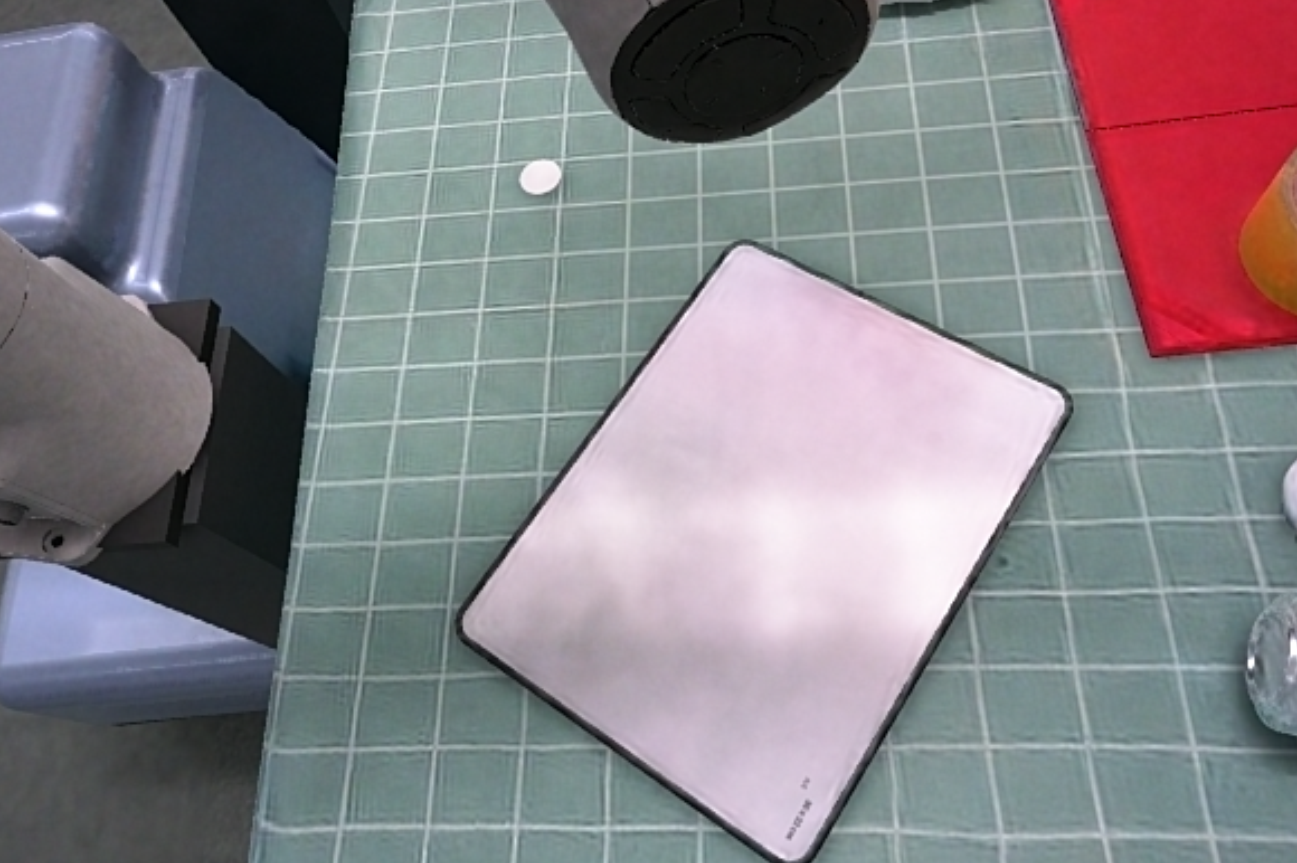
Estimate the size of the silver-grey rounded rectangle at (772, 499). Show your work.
Physical span ≈ 30.1 cm
Opposite edges: (623, 757), (887, 302)
Apparent span = √((887 - 623)² + (757 - 302)²) = 526 px
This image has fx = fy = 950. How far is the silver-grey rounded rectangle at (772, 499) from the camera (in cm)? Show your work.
Depth = focal length × physical span / apparent span = 950 × 30.1 / 526 = 54.4 cm
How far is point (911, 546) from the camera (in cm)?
50.9
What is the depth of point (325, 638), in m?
0.541
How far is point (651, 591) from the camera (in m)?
0.519
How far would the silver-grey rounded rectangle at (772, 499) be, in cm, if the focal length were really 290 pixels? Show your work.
Depth = focal length × physical span / apparent span = 290 × 30.1 / 526 = 16.6 cm
